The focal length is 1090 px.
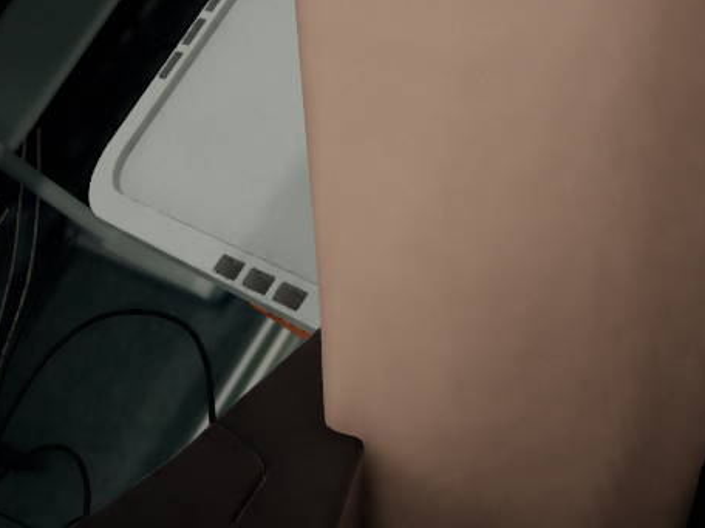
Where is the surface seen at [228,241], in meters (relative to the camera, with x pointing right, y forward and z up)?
(-0.032, 0.277, 0.006)

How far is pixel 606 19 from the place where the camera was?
0.198ft

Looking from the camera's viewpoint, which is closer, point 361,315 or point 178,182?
point 361,315

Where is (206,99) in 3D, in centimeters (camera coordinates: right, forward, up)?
(-4.3, 31.9, 4.8)

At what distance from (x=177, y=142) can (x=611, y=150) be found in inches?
10.41

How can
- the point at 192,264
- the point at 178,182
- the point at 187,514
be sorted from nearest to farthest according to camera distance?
the point at 187,514 → the point at 192,264 → the point at 178,182

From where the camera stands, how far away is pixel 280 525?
6.2 cm

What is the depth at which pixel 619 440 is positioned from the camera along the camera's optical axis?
6.8 cm

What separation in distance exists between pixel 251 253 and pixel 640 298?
8.16 inches

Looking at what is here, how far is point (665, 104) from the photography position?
0.202 feet

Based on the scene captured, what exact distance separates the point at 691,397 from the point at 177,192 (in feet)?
0.808

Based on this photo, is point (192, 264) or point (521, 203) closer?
point (521, 203)

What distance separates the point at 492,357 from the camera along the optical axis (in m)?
0.069

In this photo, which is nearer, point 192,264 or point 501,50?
point 501,50

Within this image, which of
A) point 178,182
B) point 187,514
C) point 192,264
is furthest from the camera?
point 178,182

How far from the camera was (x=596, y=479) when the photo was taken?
0.069 metres

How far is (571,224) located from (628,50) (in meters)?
0.011

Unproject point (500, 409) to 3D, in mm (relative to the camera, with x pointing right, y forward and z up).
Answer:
(9, 70, -9)

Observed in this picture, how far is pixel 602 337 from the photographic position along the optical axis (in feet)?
0.216

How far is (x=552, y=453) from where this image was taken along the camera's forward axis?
69 mm

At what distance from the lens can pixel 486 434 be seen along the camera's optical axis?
70 mm
